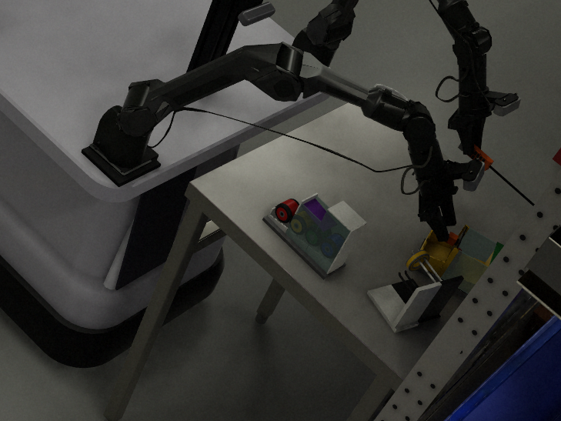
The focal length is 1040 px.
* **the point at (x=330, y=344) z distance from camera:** 2.9 metres
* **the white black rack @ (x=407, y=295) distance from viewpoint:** 1.9 metres
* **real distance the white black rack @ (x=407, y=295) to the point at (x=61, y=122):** 0.7 metres
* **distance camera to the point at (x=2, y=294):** 2.5 metres
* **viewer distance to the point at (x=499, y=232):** 2.2 metres
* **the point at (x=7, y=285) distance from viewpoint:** 2.5 metres
